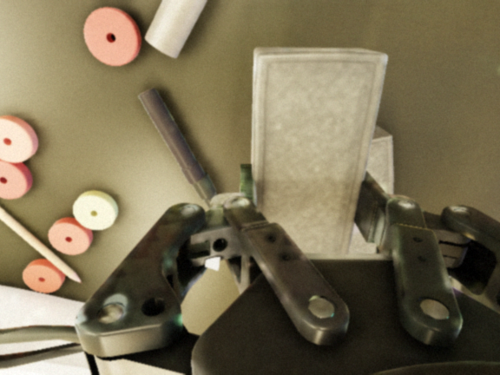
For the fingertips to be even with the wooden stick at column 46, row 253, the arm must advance 98mm.
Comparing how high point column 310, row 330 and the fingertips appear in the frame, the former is lower.
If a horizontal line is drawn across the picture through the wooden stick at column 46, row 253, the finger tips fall above it.
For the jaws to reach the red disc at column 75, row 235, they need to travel 183mm left, 102mm down and 94mm forward.
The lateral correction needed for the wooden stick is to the left.
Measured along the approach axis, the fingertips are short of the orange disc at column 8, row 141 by 96mm.
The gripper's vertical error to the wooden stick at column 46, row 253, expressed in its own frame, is 125mm down.
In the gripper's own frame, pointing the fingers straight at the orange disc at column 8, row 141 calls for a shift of 216mm left and 12mm down.
